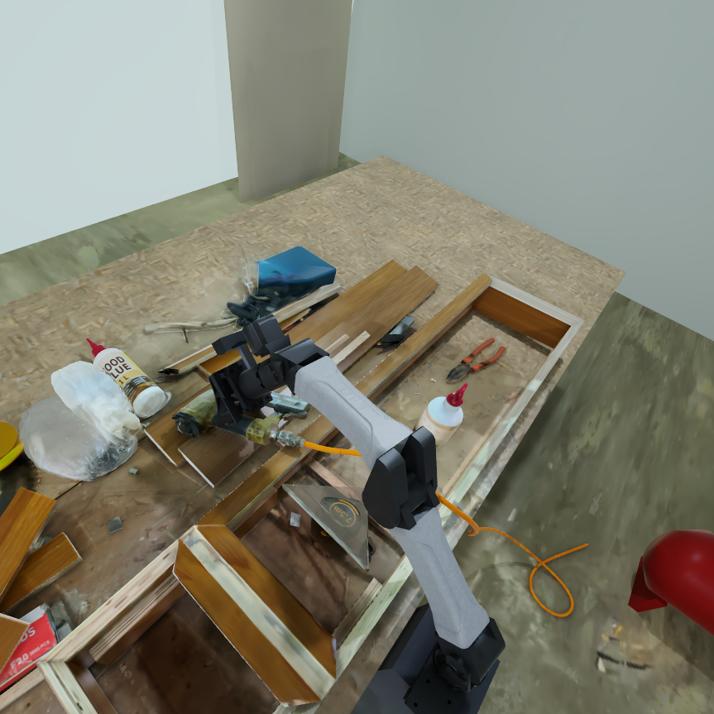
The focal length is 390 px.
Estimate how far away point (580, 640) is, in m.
1.47
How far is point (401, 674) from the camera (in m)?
0.65
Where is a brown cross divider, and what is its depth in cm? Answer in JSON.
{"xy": [294, 634], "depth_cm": 55.5}
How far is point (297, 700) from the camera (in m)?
0.51
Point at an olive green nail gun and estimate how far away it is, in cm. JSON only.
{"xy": [288, 408], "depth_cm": 80.9}
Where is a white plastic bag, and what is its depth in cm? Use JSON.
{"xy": [96, 408], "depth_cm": 71.6}
